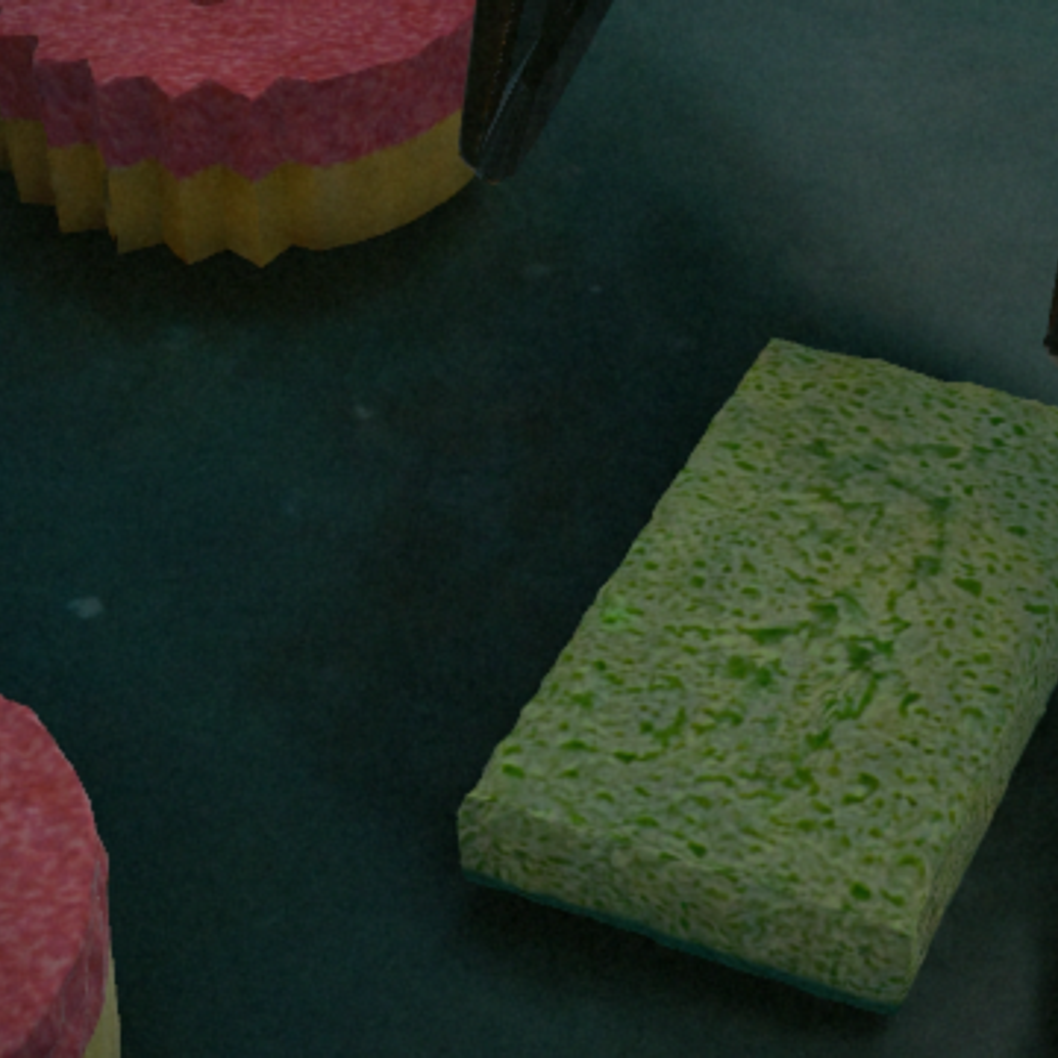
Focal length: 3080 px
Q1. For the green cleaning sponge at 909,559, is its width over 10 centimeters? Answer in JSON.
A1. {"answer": false}

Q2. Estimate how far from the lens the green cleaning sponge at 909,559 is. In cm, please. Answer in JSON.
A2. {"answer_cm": 47.7}

